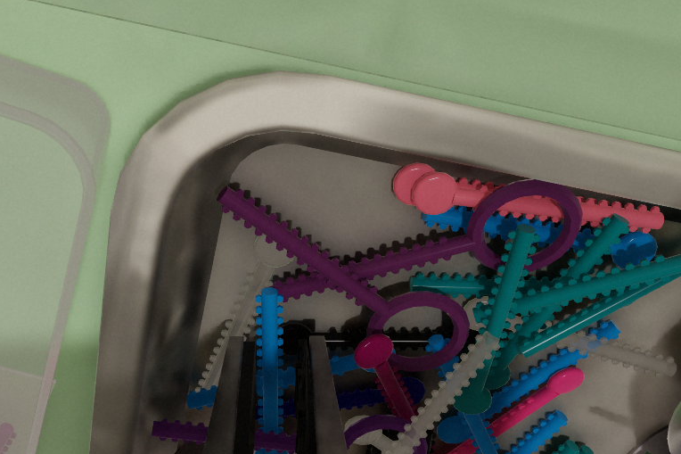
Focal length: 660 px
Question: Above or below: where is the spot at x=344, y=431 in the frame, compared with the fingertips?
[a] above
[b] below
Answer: b

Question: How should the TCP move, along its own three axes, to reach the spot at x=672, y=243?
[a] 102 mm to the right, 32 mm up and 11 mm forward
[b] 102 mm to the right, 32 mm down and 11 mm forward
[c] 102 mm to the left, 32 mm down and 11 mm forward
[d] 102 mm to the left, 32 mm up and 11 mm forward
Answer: a

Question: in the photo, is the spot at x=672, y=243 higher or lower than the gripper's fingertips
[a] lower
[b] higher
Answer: b

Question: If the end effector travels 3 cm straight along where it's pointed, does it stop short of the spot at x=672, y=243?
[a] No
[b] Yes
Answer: a

